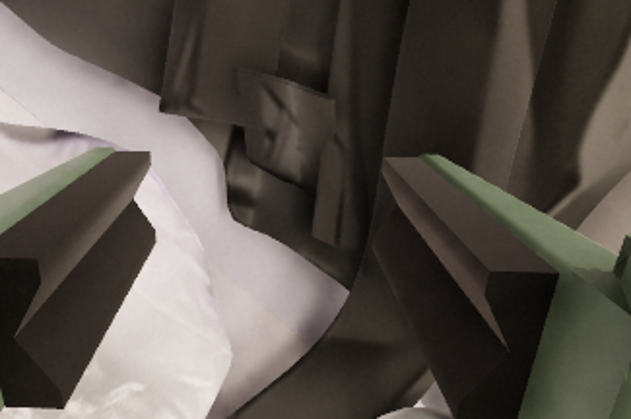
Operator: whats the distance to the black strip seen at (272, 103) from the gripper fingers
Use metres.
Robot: Roughly 0.051 metres.
